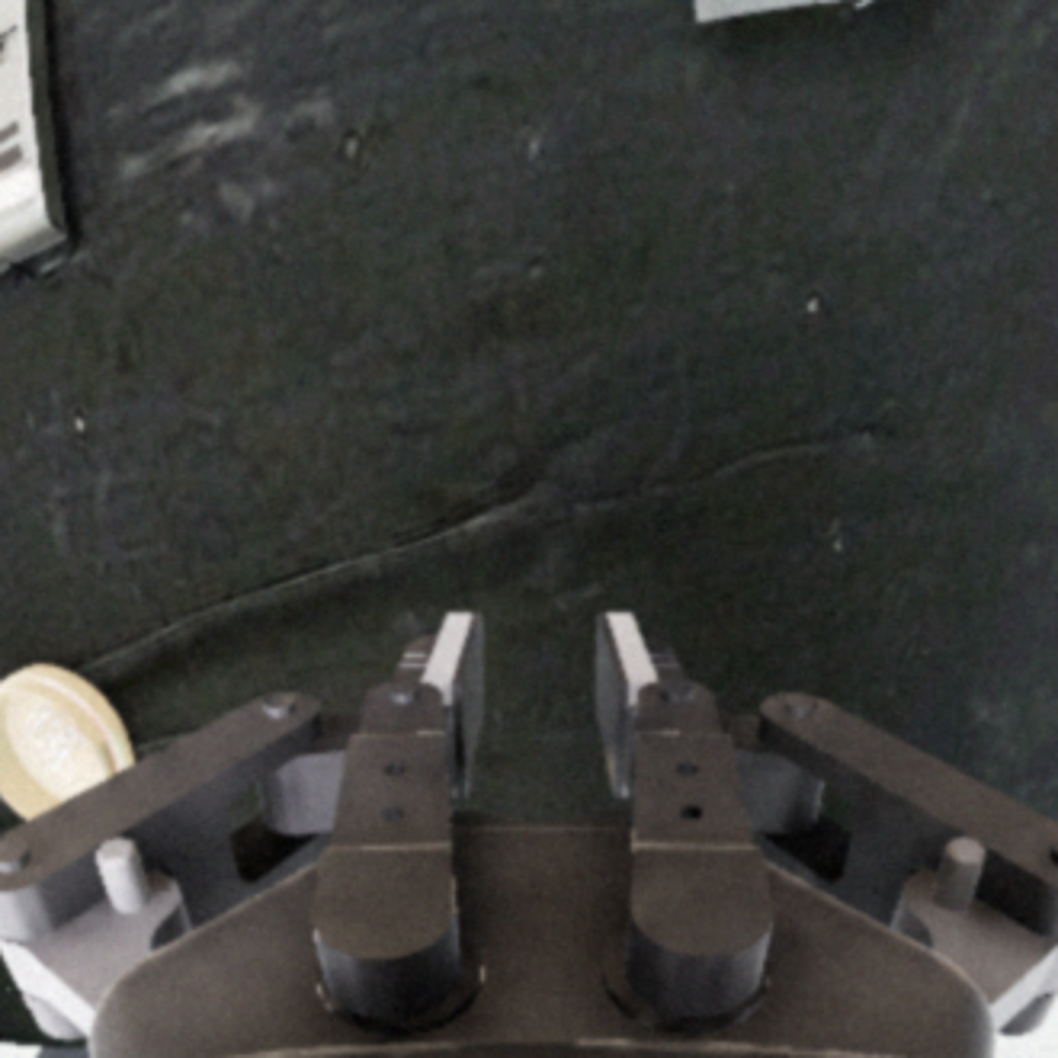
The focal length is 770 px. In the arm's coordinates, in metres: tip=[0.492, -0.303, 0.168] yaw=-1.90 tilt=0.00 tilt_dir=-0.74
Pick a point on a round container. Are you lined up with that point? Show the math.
Round container: pixel (30, 793)
Going straight down, the gripper lands at: (538, 532)
Gap right in the picture ≈ -0.237 m
Gap up in the picture ≈ -0.121 m
Picture right, in the arm's axes = (cos(yaw), sin(yaw)) = (cos(-1.90), sin(-1.90)) = (-0.323, -0.946)
Picture up, in the arm's axes = (-sin(yaw), cos(yaw)) = (0.946, -0.323)
Move = gap right × picture right + gap up × picture up = -0.237 × (-0.323, -0.946) + (-0.121) × (0.946, -0.323) = (-0.038, 0.263) m
Goal = tip + move = (0.492, -0.303) + (-0.038, 0.263) = (0.454, -0.040) m
Distance to move = √((-0.038)² + 0.263²) = 0.266 m
Lined up (within 0.02 m)? 0.266 ≥ 0.02, so no
